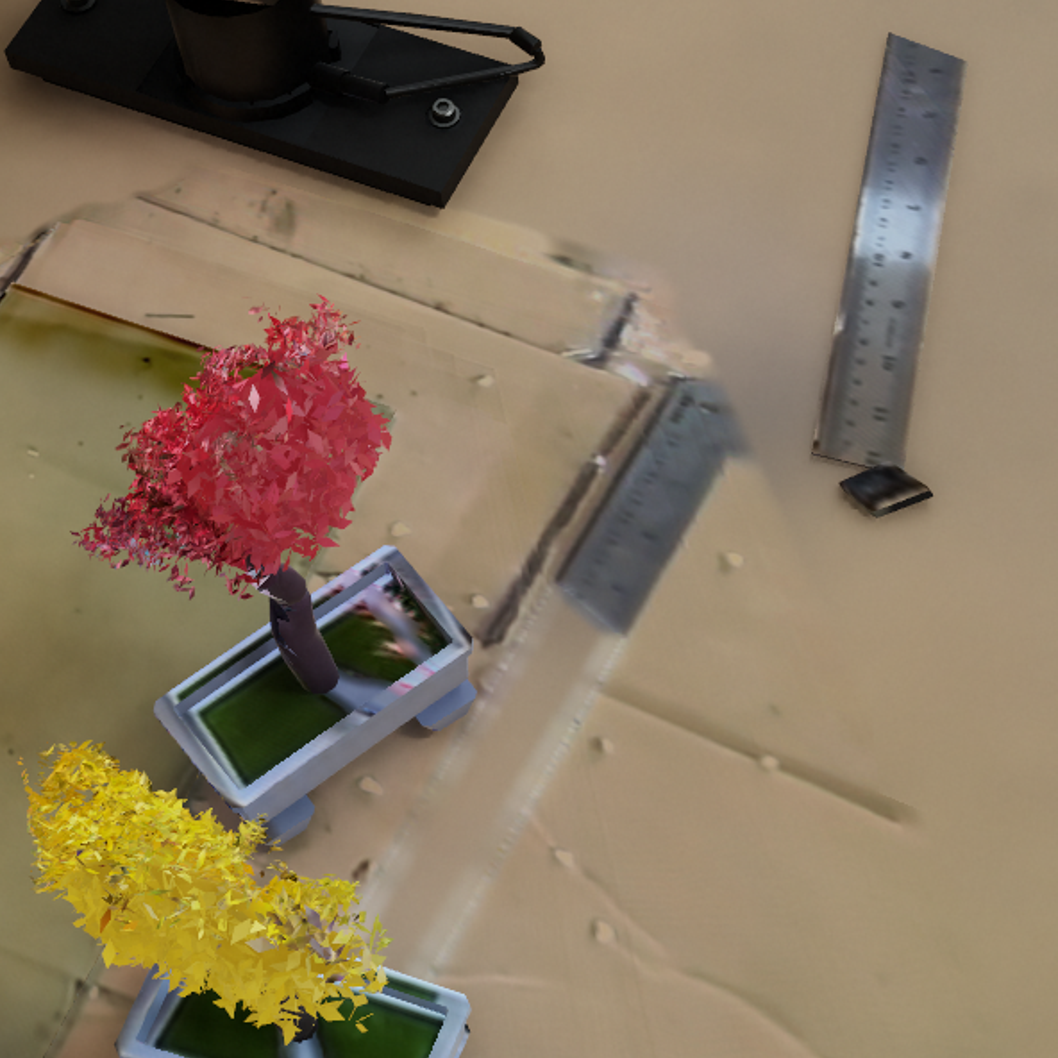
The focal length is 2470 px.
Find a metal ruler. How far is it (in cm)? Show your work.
Pixel: (910, 177)
Opposite edges: (849, 244), (936, 260)
Apparent size = √((936 − 849)² + (260 − 244)²) = 88 px
Physical size ≈ 3.6 cm
Depth = focal length × physical size ÷ apparent size = 2470 × 3.6 ÷ 88 = 101.0 cm
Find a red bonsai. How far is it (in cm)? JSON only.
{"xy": [311, 658], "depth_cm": 85.8}
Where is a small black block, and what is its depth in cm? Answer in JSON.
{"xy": [903, 490], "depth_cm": 94.8}
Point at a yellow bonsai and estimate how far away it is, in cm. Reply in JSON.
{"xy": [201, 1019], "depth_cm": 81.9}
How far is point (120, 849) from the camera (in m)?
0.65
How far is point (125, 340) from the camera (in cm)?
99.9
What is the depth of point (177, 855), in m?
0.68
